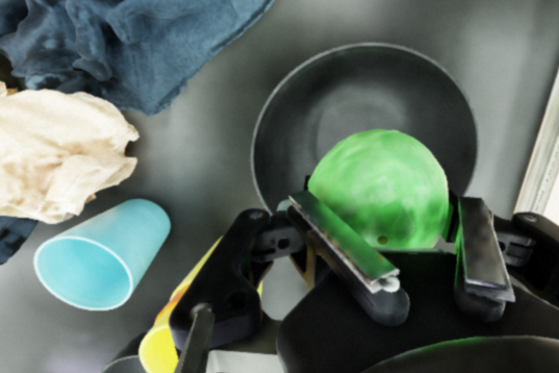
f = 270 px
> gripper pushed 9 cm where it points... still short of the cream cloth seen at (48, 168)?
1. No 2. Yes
1
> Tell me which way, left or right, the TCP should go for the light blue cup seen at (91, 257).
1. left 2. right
1
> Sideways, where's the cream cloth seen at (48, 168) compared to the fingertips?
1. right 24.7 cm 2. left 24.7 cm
2
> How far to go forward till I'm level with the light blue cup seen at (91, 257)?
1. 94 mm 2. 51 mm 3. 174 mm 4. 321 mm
2
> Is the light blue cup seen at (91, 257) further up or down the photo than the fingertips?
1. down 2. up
1
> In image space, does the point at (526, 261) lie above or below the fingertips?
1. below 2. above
1
